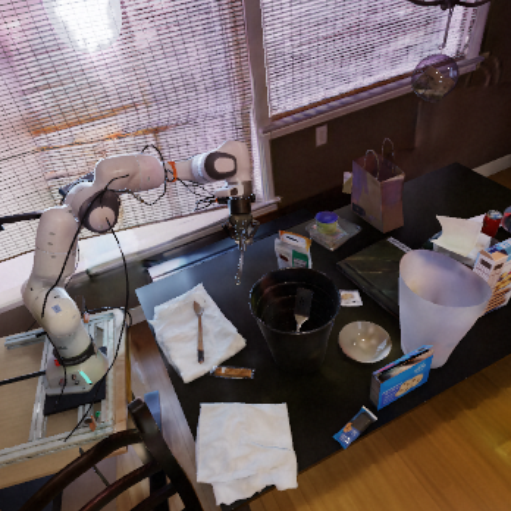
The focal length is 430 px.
* **the blue snack bar box at <389, 376> vs the brown paper bag farther:** The brown paper bag
* **the black bucket depth estimate:** 146 cm
* **the blue snack bar box at <389, 376> / the white translucent bin at <432, 292> distance:** 35 cm
* **real width of the black bucket:** 25 cm
* **farther from lens, the white translucent bin or the dark brown chair at <146, 426>:** The white translucent bin
